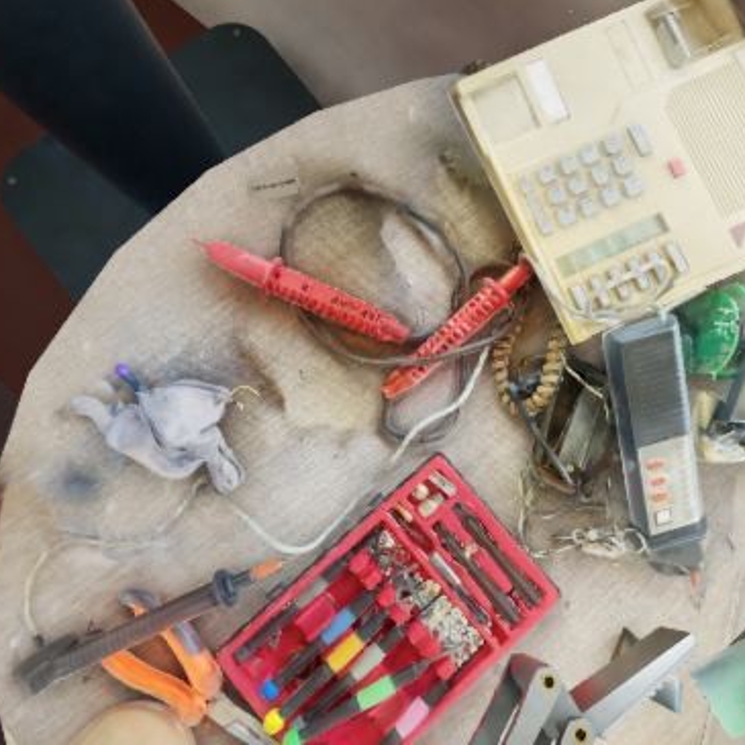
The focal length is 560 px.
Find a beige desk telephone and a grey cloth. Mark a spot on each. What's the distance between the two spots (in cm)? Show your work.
Beige desk telephone: pixel (686, 152), depth ≈ 40.4 cm
Grey cloth: pixel (172, 415), depth ≈ 40.5 cm
Offset across the image ≈ 41.6 cm
Depth offset = 40.5 - 40.4 = 0.1 cm
Distance = sqrt(offset across the image^2 + depth offset^2) = sqrt(41.6^2 + 0.1^2) = 41.6 cm
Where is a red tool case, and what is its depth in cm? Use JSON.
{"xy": [443, 623], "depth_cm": 41.0}
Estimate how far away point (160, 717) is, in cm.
38.9
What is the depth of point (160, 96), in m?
0.598
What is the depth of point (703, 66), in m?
0.411
